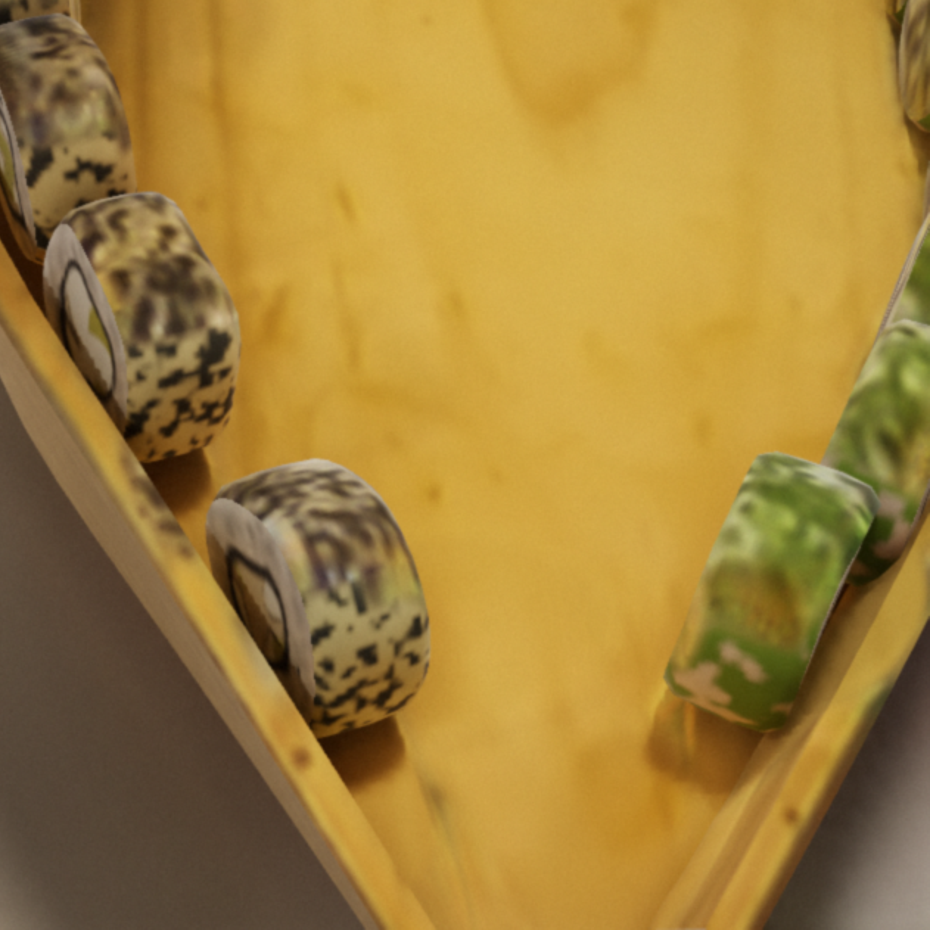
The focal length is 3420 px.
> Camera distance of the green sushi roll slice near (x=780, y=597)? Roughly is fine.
53cm
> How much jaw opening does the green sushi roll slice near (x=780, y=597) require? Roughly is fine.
2cm
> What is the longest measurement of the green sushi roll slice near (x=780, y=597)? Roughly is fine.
4cm
